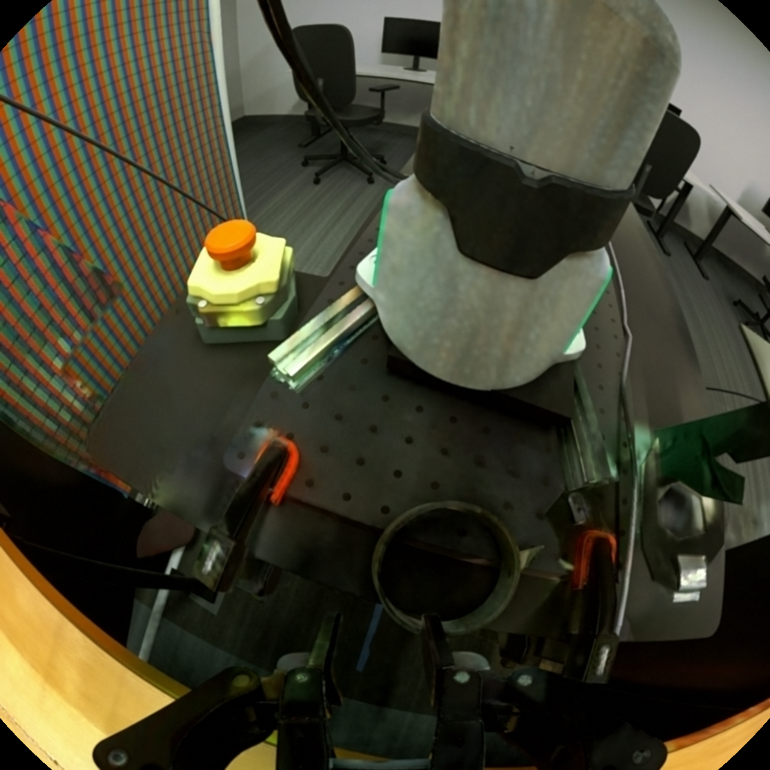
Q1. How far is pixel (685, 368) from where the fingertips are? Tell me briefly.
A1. 0.434 meters.

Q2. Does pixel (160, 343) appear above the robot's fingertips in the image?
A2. Yes.

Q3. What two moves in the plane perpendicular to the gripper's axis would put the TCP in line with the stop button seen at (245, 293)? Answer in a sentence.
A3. It's 0.102 meters left and 0.177 meters up in the gripper's frame.

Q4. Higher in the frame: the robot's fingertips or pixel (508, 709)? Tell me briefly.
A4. The robot's fingertips are higher in the frame.

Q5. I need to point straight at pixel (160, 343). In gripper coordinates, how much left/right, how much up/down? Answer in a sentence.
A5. The in-plane displacement from the gripper axis to pixel (160, 343) amounts to 0.206 meters left and 0.150 meters up.

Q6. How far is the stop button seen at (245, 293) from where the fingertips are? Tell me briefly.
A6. 0.232 meters.

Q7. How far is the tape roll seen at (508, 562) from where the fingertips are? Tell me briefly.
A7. 0.094 meters.

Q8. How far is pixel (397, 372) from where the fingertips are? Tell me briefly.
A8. 0.181 meters.

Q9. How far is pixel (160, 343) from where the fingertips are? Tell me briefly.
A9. 0.294 meters.

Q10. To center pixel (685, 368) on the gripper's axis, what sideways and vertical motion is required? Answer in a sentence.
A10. The alignment correction needed for pixel (685, 368) in the gripper's frame is 0.368 meters right and 0.133 meters up.

